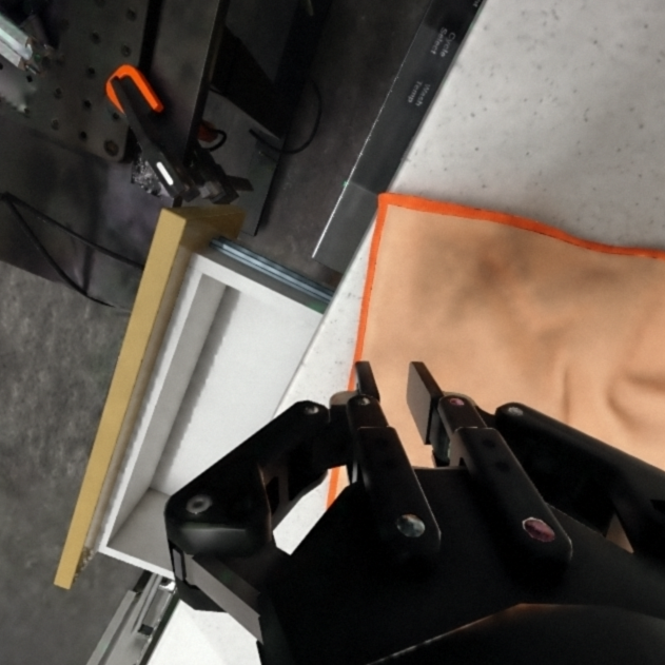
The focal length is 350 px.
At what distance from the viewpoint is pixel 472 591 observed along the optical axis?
0.07 meters

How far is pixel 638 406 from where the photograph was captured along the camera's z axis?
22.8cm

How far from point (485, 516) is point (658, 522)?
0.04 m

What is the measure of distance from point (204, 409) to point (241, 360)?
3.51 inches

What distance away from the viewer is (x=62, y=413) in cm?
137.0

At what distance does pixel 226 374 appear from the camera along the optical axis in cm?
43.6

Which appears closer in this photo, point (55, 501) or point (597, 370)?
point (597, 370)

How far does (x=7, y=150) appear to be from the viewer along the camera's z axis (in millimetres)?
338

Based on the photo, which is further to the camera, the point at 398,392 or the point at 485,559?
the point at 398,392

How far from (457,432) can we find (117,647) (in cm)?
190.9

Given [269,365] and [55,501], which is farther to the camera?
[55,501]

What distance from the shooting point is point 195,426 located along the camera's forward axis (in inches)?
18.39

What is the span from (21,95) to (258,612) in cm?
43.5

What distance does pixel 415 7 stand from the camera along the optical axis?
0.86 m

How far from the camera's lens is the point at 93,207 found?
351mm

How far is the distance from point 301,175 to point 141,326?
2.795 feet

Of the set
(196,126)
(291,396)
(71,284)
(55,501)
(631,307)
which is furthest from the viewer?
(55,501)

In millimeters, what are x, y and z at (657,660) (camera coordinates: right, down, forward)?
(30, 31, 33)

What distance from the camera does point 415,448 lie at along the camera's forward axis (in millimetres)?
259

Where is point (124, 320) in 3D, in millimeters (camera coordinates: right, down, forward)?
(-708, -39, 1210)

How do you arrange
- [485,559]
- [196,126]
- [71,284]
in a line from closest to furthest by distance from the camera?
1. [485,559]
2. [196,126]
3. [71,284]

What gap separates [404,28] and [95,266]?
0.95 meters

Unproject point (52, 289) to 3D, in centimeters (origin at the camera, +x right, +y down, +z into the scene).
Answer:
(-93.6, -14.4, 118.5)
